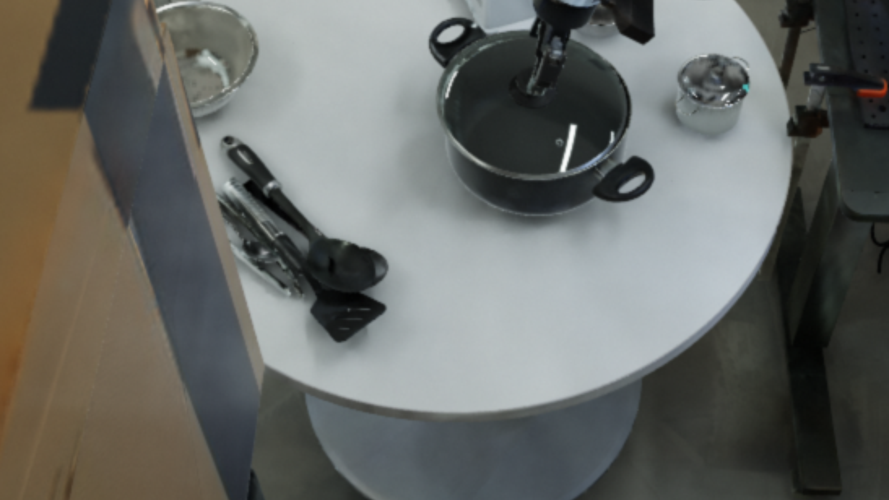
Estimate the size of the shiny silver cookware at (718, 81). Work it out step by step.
Real size ≈ 8.9 cm
Edge pixels: (681, 81), (747, 81)
Apparent size = 747 - 681 = 66 px
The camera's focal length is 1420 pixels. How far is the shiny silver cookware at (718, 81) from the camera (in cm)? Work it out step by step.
Distance = focal length × real size / apparent size = 1420 × 8.9 / 66 = 191.5 cm
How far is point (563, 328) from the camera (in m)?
1.75
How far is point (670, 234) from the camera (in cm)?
184.5
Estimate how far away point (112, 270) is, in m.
0.94
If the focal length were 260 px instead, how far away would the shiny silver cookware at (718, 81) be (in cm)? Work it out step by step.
Distance = focal length × real size / apparent size = 260 × 8.9 / 66 = 35.1 cm
